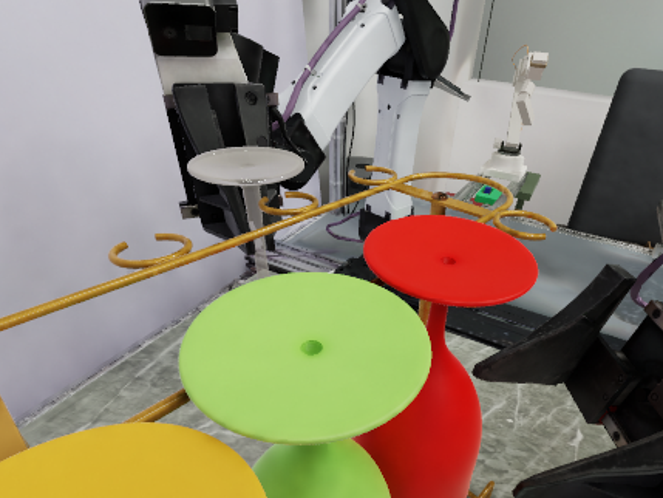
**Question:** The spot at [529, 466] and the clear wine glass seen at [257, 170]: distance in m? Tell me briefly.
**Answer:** Roughly 0.442 m in a straight line.

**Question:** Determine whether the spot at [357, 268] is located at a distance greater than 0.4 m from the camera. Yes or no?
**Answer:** yes

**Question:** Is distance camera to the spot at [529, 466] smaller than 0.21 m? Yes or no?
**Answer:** no

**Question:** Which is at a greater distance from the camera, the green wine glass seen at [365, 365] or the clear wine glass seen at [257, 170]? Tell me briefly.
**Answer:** Looks like the clear wine glass.

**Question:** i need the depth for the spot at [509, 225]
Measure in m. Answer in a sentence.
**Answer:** The camera is 1.035 m from the spot at [509, 225].

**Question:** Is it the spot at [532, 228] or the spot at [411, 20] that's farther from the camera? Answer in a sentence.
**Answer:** The farther one is the spot at [532, 228].

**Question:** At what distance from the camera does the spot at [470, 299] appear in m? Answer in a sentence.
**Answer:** It's roughly 0.144 m from the lens.

